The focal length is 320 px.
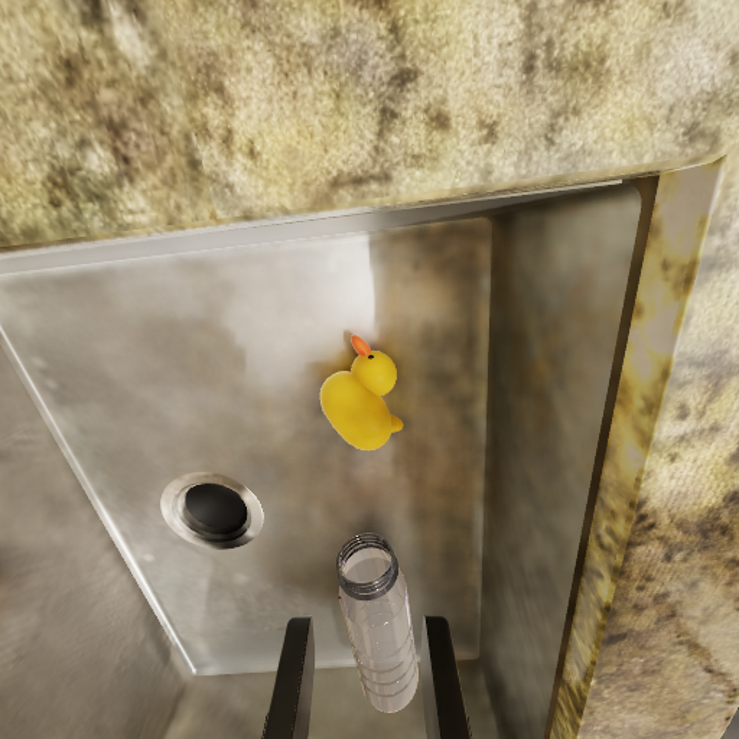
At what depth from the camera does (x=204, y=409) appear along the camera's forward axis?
0.935ft

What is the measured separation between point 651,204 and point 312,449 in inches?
10.95

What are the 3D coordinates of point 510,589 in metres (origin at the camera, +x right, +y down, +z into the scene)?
(0.116, 0.181, 0.260)

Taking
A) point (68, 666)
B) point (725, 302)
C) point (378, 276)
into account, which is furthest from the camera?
point (68, 666)

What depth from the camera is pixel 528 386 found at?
0.622 ft

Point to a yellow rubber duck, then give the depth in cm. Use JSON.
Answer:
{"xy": [342, 397], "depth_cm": 22.9}

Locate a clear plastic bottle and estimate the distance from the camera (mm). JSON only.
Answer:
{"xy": [377, 570], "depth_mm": 360}

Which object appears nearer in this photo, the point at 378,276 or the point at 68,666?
the point at 378,276

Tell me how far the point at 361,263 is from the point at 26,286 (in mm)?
259

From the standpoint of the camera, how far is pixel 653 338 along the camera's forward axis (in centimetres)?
10.3

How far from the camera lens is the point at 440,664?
79 millimetres

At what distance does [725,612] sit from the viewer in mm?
142

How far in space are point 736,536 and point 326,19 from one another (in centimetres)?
21.8

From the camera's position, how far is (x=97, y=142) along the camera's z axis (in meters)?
0.078

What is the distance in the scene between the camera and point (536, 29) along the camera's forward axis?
70mm

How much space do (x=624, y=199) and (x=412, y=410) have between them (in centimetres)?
20.7

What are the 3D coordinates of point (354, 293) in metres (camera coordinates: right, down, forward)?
(-0.012, -0.059, 0.246)

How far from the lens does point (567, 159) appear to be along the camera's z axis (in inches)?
3.10

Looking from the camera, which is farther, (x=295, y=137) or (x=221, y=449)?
(x=221, y=449)
